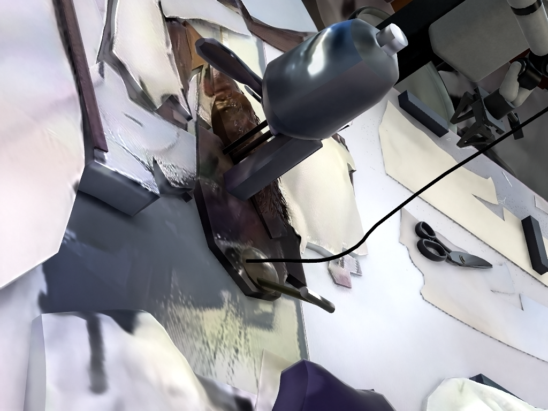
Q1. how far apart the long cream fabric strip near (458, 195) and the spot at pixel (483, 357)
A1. ~0.45 m

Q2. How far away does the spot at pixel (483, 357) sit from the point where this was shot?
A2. ~3.29 m

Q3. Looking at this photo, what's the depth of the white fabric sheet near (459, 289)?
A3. ~3.36 m

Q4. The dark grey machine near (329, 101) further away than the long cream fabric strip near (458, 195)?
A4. no

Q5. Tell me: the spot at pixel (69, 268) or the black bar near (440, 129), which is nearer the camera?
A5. the spot at pixel (69, 268)

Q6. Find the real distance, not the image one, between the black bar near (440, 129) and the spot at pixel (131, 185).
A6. ~1.29 m

